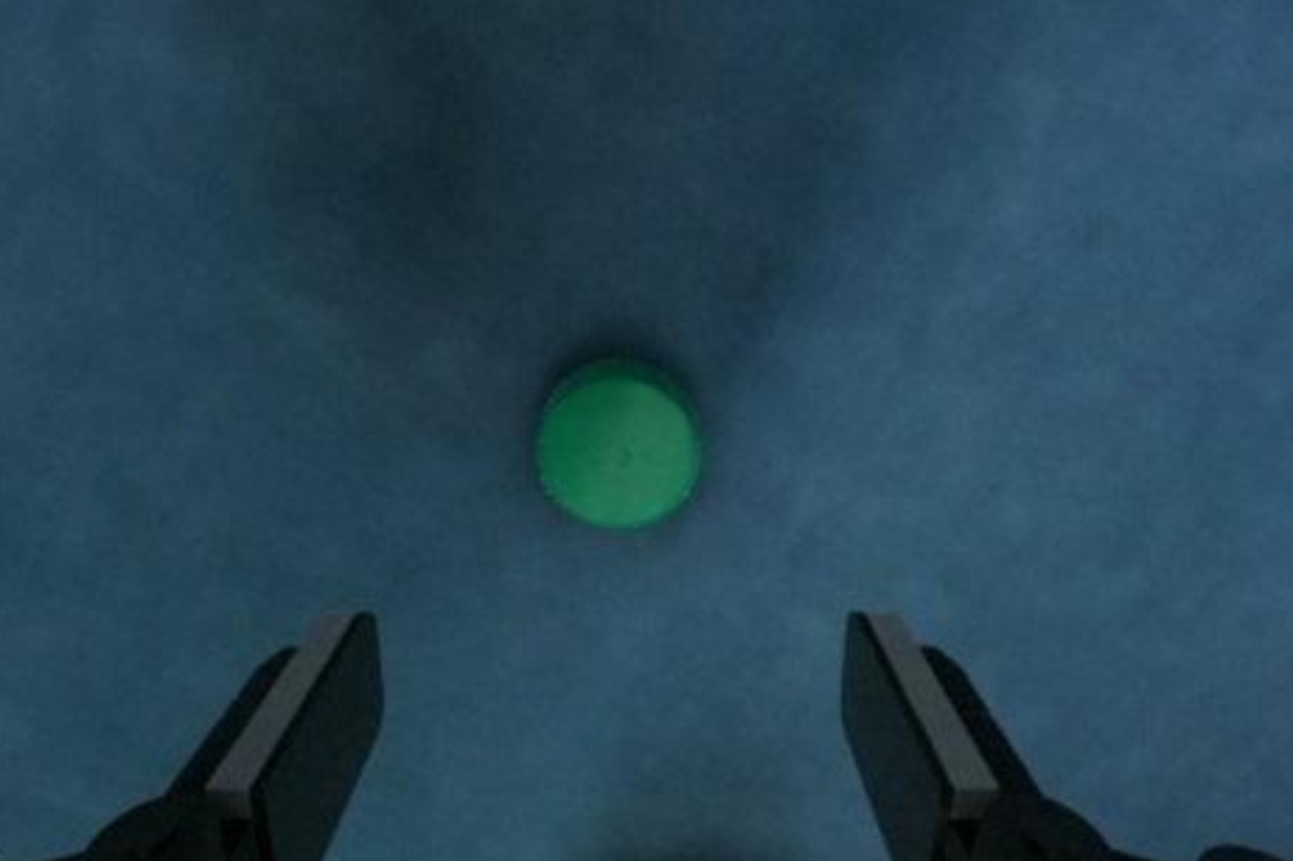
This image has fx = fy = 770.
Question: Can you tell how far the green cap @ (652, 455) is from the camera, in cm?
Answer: 19cm

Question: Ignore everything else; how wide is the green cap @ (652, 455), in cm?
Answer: 4cm

